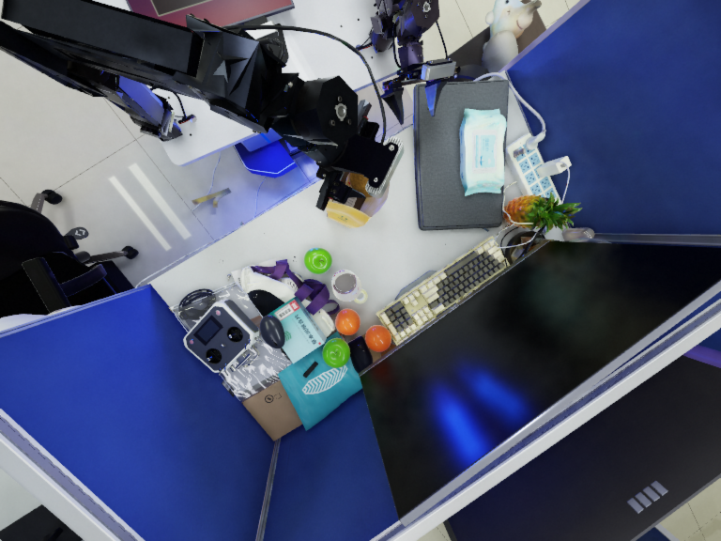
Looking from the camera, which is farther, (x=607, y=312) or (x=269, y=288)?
(x=269, y=288)

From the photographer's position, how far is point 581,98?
0.676 meters

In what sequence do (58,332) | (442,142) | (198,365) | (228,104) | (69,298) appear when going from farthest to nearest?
1. (69,298)
2. (442,142)
3. (198,365)
4. (58,332)
5. (228,104)

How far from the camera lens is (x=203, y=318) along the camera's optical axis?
0.710m

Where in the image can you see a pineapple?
(542,215)

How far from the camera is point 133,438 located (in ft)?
1.553

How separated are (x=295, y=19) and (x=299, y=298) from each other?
732 millimetres

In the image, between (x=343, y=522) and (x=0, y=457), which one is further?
(x=343, y=522)

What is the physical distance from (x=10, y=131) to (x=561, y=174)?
89.59 inches

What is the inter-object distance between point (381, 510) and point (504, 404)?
0.314 m

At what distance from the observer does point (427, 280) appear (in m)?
0.833

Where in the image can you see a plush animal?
(516, 20)

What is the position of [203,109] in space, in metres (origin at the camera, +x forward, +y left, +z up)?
(0.708, 0.408, 0.418)

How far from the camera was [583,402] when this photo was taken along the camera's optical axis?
0.474m

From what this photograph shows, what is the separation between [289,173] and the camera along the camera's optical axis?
145.3 cm

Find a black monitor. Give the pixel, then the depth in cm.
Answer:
(476, 390), 44.6 cm

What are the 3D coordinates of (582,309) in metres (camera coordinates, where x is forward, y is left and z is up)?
(0.461, -0.375, -0.066)

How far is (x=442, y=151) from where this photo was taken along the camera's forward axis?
79.3cm

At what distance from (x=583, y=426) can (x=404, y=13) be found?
902 millimetres

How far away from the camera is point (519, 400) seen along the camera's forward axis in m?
0.388
